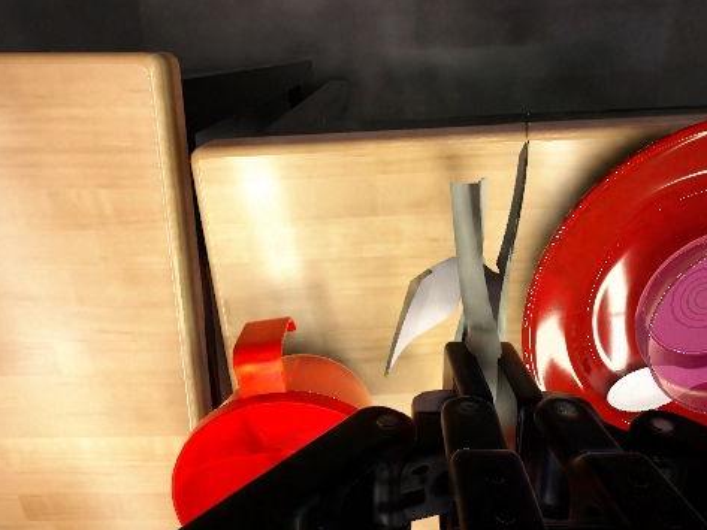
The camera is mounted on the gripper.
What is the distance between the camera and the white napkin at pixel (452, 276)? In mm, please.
278 millimeters

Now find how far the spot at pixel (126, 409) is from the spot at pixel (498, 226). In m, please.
0.289 meters

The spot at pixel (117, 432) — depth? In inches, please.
16.1 inches

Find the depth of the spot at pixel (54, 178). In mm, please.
341 millimeters

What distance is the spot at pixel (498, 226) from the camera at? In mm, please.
344 millimeters

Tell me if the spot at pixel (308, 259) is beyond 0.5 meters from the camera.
No

